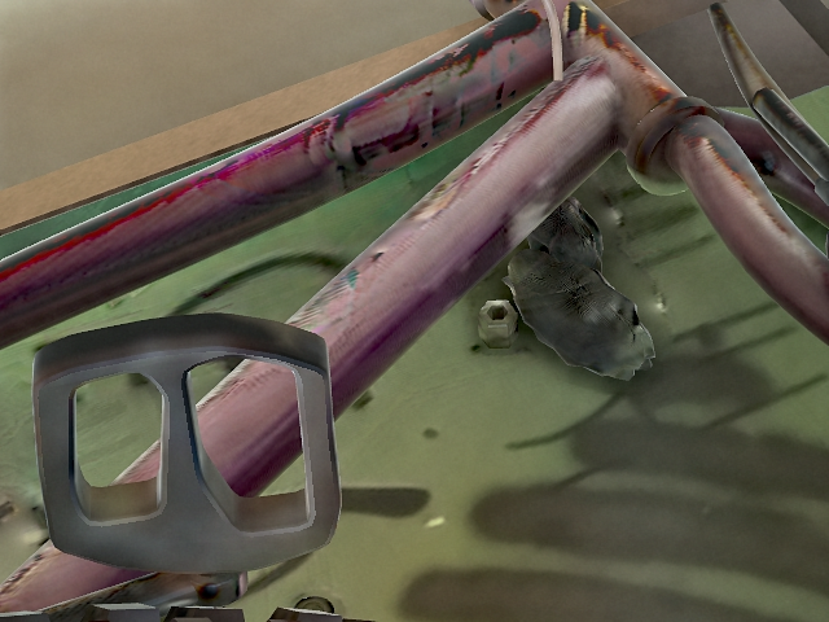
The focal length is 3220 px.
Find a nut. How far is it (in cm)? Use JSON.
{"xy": [499, 315], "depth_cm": 142.5}
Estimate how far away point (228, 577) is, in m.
1.036
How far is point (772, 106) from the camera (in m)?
1.360
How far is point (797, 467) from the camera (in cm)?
136.5
